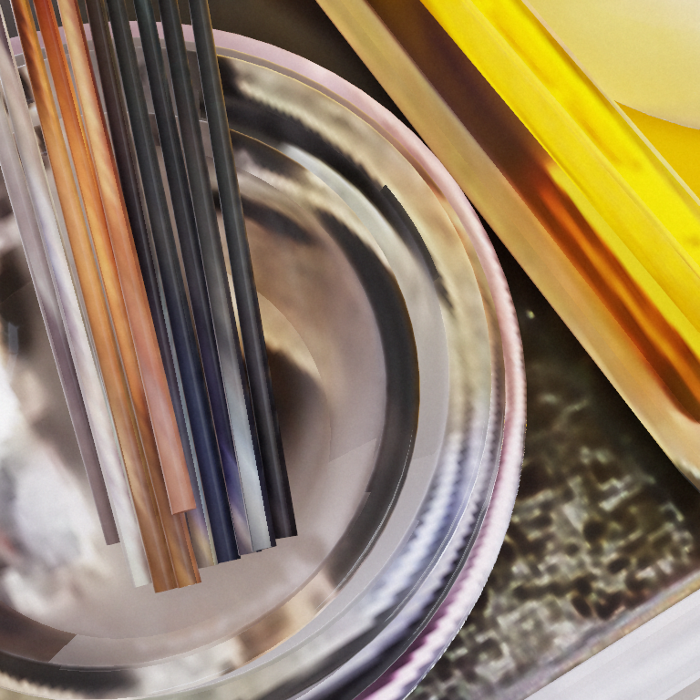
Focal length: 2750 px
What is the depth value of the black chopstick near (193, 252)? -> 726 mm from the camera.
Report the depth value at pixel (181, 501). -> 718 mm, roughly.
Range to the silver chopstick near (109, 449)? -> Close to 727 mm.
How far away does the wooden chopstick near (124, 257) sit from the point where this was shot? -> The depth is 725 mm.
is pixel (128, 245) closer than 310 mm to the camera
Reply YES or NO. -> NO
